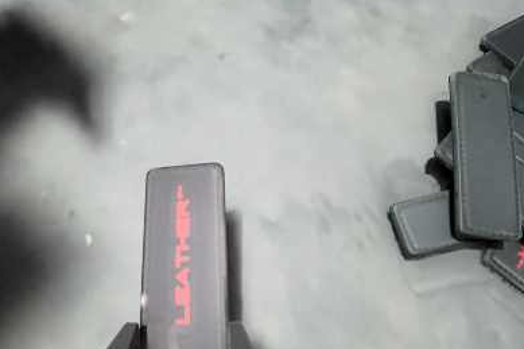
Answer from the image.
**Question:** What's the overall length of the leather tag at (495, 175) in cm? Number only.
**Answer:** 6.4

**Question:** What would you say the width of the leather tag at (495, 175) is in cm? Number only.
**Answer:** 2.2

